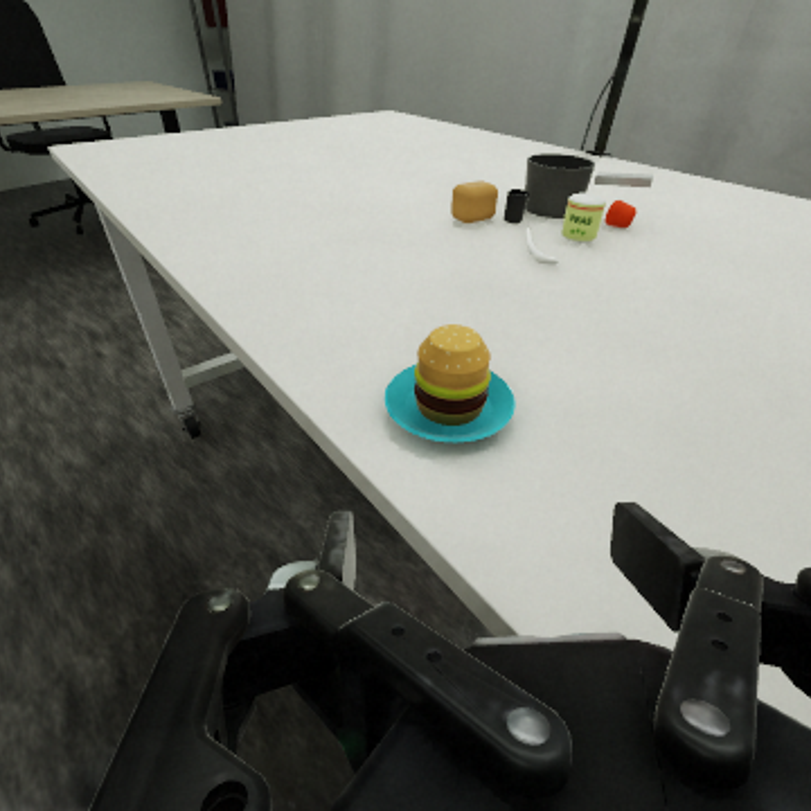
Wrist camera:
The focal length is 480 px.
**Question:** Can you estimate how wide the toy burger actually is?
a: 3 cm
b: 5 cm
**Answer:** b

